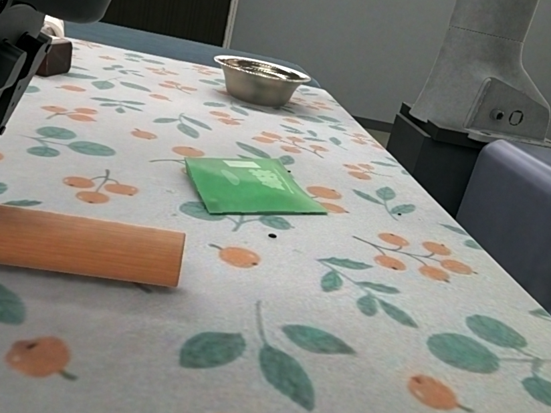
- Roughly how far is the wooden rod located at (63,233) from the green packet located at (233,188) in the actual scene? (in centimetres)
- Looks like 17.0 cm.
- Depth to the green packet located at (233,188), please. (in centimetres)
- I'd estimate 40.0 cm.
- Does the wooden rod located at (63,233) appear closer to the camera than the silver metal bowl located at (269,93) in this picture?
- Yes
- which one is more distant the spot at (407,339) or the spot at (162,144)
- I think the spot at (162,144).
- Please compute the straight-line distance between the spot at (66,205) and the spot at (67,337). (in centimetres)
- My estimate is 13.0 cm.
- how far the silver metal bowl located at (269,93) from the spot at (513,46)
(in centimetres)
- Approximately 35.9 cm.
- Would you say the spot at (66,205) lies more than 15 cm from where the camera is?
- Yes
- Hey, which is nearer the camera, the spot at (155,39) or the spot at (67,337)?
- The closer one is the spot at (67,337).
